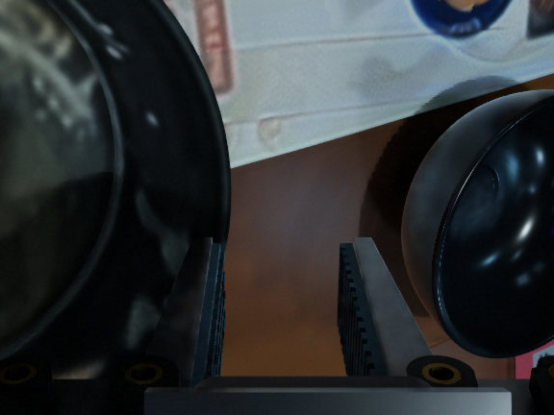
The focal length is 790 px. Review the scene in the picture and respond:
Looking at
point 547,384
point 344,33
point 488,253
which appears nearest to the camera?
point 547,384

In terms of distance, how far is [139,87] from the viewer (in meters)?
0.23

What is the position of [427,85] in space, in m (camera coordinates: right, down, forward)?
(0.063, -0.051, 0.331)

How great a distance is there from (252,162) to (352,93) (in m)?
0.05

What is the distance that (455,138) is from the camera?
30.1 centimetres

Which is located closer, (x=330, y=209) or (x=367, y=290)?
(x=367, y=290)

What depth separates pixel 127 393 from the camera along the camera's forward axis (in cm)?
12.0

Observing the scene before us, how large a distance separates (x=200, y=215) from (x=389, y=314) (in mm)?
91

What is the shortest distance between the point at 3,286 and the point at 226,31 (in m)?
0.12

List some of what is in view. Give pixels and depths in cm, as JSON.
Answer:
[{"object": "black bowl", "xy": [491, 276], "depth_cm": 36.6}]

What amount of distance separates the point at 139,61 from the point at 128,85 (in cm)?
1.7

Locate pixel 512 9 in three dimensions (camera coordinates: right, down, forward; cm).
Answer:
(10.1, -8.5, 34.1)

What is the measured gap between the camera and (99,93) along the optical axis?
25.2 cm

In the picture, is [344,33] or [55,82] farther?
[344,33]

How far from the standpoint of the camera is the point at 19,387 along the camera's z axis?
0.12m

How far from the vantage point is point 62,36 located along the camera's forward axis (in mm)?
240

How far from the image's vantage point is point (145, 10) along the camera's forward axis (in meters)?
0.20

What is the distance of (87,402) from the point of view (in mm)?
125
